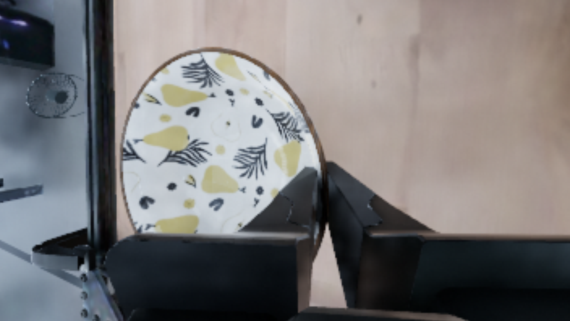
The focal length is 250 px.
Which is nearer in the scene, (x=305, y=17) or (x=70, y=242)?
(x=305, y=17)

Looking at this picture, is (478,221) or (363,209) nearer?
(363,209)

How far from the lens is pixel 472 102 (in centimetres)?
14.8

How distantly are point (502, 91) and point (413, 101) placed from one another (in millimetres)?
46

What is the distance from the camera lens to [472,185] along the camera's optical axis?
155 mm

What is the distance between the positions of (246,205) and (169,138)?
63 mm

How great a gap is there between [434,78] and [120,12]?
1.011ft

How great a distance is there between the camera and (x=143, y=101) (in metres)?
0.133

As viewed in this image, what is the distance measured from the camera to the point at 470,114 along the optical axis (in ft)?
0.488

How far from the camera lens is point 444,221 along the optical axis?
6.48 inches

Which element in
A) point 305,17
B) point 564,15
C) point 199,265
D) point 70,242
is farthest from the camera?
point 70,242

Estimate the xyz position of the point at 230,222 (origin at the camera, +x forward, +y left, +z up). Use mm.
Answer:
(162, 34, -37)

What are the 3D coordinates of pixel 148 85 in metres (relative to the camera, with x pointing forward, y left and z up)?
(0.127, 0.070, 0.040)

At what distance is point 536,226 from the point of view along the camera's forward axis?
146 mm

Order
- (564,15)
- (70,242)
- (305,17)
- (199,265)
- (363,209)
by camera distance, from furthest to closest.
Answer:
1. (70,242)
2. (305,17)
3. (564,15)
4. (363,209)
5. (199,265)

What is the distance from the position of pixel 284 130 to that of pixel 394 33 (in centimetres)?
10.0

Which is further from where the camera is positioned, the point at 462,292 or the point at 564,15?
the point at 564,15

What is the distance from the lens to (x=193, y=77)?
0.414 feet

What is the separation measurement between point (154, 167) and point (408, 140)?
0.161 meters

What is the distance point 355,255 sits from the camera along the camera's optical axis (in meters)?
0.068

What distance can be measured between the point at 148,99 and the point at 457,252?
0.473 ft

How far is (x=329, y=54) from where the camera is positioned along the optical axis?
6.94 inches

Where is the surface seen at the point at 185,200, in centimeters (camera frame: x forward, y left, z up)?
(16.3, 6.3, -2.3)
